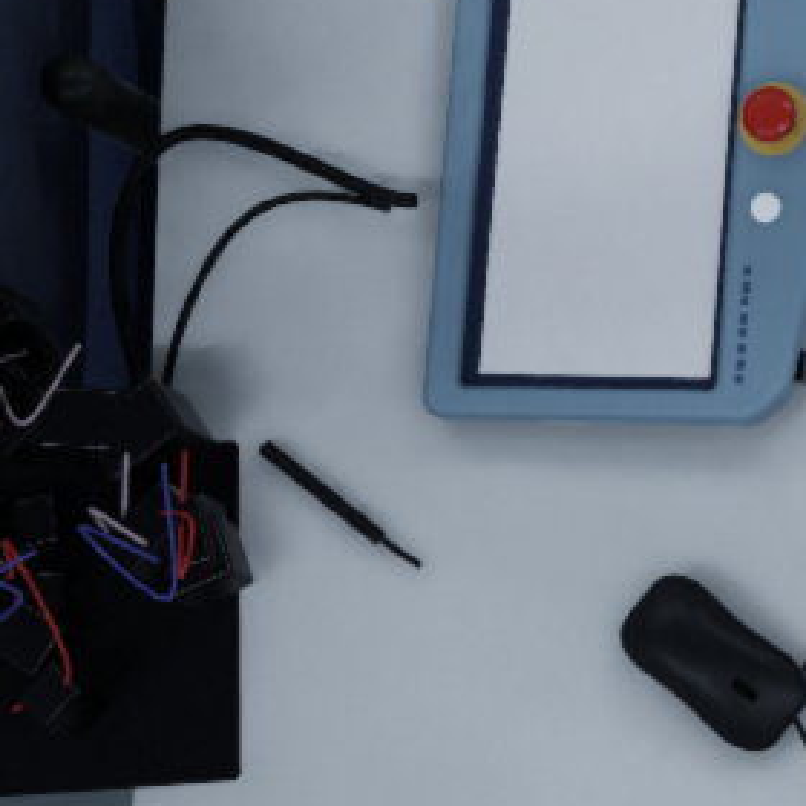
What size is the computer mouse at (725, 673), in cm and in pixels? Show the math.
Physical size ~ 11.1 cm
Endpoints: (638, 601), (789, 725)
Size in the image = sqrt((789 - 638)**2 + (725 - 601)**2) = 195 px
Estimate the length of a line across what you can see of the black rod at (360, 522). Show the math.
Physical size ~ 12.1 cm
Endpoints: (262, 445), (419, 569)
Size in the image = sqrt((419 - 262)**2 + (569 - 445)**2) = 200 px
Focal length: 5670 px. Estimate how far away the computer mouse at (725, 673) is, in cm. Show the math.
Distance = focal length * physical size / size in the image = 5670 * 11.1 / 195 = 322.8 cm
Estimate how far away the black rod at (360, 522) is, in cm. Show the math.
Distance = focal length * physical size / size in the image = 5670 * 12.1 / 200 = 343.0 cm
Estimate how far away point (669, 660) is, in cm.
318.6
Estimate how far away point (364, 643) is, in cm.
326.5
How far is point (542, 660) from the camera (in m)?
3.238
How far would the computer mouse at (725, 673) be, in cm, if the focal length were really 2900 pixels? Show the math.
Distance = focal length * physical size / size in the image = 2900 * 11.1 / 195 = 165.1 cm
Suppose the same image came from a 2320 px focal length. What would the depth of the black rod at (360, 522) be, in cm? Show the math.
Distance = focal length * physical size / size in the image = 2320 * 12.1 / 200 = 140.4 cm
